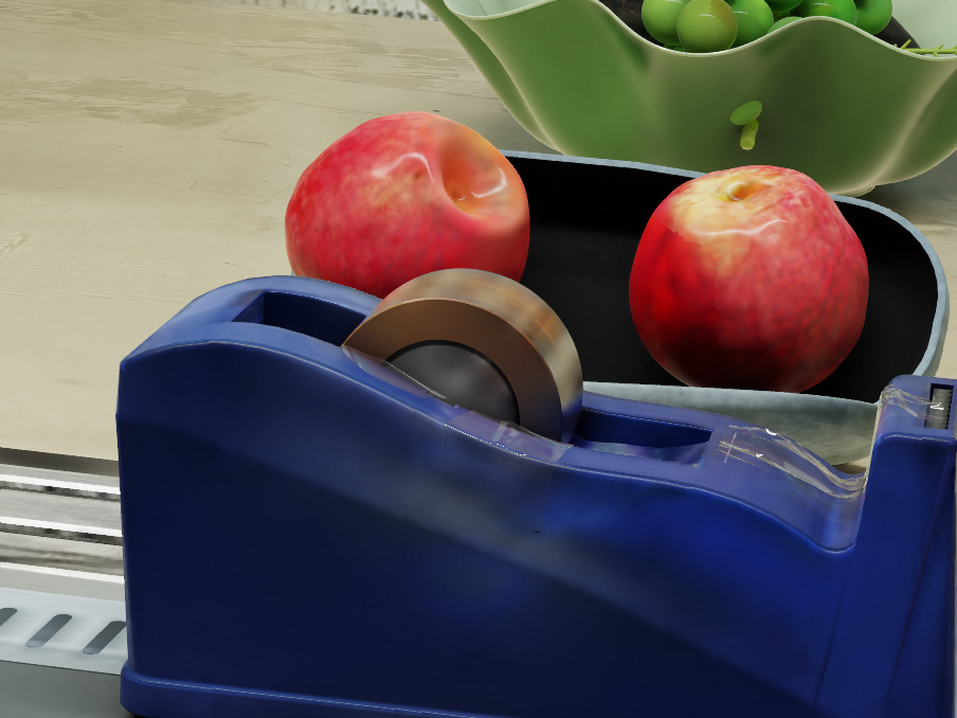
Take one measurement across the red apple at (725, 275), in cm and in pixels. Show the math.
Actual span ≈ 5.6 cm
Opposite edges: (631, 270), (869, 284)
Span in pixels = √((869 - 631)² + (284 - 270)²) = 238 px
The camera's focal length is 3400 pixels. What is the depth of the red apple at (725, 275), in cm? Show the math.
Distance from the camera = focal length · actual span / span in pixels = 3400 · 5.6 / 238 = 80.0 cm
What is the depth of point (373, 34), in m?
1.393
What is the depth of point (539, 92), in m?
1.070
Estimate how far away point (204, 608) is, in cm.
59.0
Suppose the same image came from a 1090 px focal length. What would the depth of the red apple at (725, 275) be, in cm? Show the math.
Distance from the camera = focal length · actual span / span in pixels = 1090 · 5.6 / 238 = 25.6 cm
